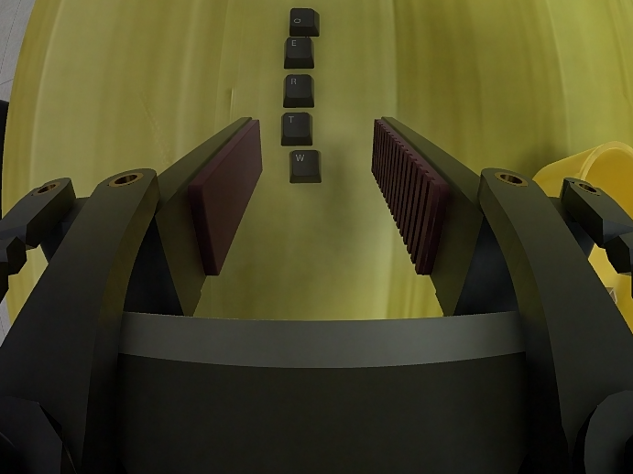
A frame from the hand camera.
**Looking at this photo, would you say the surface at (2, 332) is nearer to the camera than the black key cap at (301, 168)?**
No.

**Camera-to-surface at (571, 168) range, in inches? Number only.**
5.3

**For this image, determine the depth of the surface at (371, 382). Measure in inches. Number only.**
0.8

